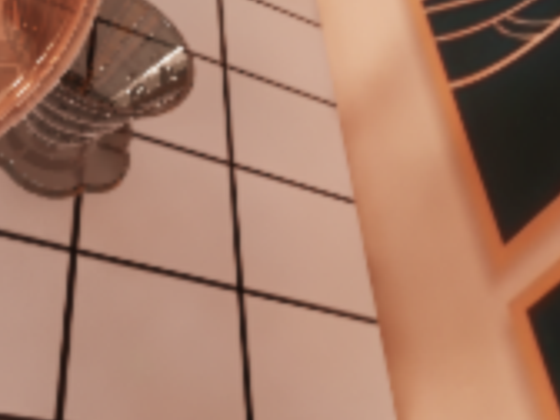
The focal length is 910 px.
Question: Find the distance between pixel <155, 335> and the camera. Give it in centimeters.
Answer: 49.7

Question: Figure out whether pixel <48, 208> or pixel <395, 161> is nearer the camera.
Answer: pixel <48, 208>

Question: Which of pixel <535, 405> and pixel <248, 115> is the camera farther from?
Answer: pixel <248, 115>

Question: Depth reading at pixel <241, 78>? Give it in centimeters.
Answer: 67.4

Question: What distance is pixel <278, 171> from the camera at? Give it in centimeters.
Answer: 62.9

